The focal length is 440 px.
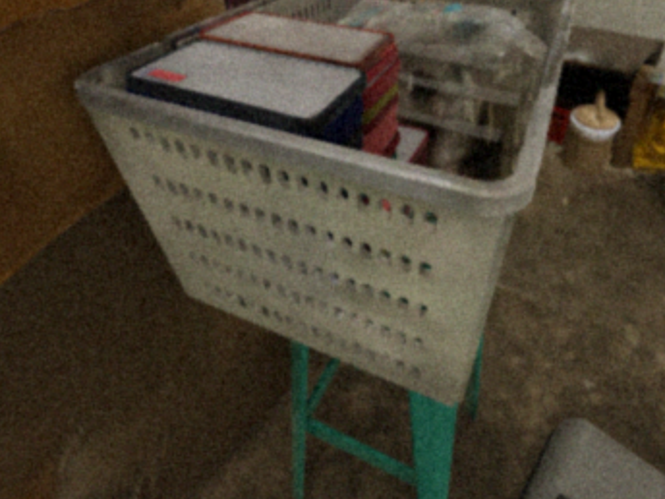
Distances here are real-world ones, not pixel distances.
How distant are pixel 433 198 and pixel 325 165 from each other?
63mm

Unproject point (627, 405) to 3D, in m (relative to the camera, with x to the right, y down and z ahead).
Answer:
(0.623, 0.295, 0.959)

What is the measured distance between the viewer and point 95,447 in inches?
29.04

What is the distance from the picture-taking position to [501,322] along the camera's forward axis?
111.4 cm

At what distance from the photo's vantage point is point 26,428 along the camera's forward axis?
63.7 cm

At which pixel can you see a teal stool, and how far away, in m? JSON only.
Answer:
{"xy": [435, 467], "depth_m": 0.644}

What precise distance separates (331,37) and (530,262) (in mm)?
1055

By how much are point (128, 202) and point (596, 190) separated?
4.608ft

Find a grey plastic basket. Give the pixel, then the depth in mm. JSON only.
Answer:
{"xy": [176, 147], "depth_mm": 316}

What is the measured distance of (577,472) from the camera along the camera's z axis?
0.73m

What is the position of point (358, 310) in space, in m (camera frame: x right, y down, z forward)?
(0.026, 0.035, 0.357)

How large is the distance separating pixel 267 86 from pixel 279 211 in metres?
0.09

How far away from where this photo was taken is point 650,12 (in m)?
1.52

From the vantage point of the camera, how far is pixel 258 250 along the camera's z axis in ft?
1.23

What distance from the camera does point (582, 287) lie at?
3.764 feet

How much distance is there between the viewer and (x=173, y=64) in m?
0.32

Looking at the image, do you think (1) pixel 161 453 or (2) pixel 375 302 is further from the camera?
(1) pixel 161 453
